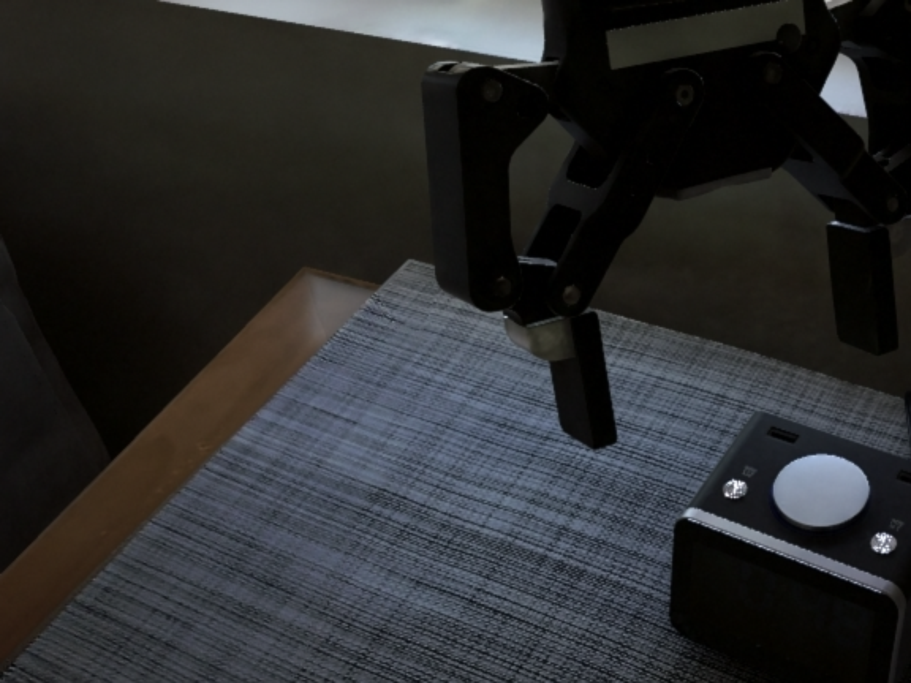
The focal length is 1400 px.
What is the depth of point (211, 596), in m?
0.648
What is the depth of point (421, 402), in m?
0.731
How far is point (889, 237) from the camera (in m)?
0.396
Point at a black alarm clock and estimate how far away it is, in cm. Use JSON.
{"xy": [850, 588], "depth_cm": 53.4}
